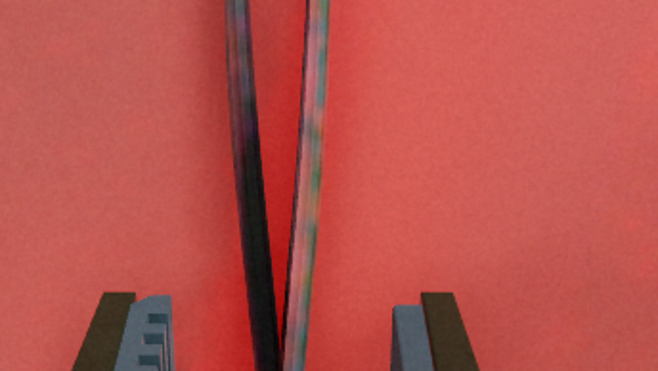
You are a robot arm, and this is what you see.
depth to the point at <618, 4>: 0.16 m
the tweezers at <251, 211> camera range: 0.15 m
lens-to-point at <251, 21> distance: 0.15 m
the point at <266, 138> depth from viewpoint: 0.16 m
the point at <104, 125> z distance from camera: 0.15 m
